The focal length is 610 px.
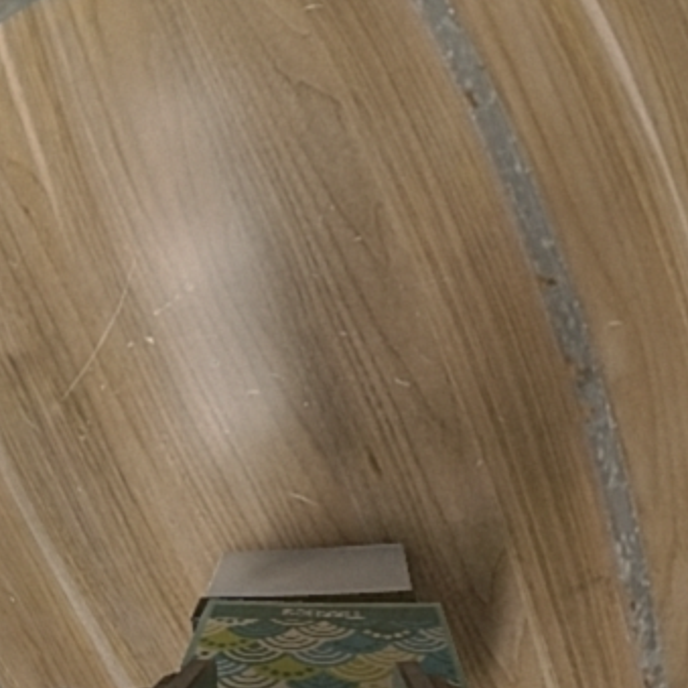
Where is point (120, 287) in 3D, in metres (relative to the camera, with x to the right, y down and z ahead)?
(-0.126, -0.035, 0.332)

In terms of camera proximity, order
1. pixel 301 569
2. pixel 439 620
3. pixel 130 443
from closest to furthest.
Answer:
1. pixel 439 620
2. pixel 301 569
3. pixel 130 443

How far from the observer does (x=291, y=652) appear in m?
0.219

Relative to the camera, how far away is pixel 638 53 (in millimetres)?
324

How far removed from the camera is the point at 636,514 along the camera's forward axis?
0.350 metres

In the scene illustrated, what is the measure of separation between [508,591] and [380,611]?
13.6 cm

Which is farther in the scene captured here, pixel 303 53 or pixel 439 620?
pixel 303 53

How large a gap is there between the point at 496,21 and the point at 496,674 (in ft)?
1.365

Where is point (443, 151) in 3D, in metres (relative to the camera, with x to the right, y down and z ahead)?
(0.055, -0.109, 0.329)

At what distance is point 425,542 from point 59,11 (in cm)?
40.1

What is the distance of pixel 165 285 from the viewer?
33.2 cm

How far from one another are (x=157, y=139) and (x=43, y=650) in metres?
0.347

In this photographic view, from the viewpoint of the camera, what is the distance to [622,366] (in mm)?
341

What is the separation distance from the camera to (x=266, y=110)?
1.066ft

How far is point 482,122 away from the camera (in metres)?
0.327

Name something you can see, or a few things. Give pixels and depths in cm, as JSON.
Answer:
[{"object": "white box", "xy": [309, 575], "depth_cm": 31.2}]

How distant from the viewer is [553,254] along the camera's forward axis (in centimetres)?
33.5

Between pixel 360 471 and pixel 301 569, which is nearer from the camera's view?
pixel 301 569
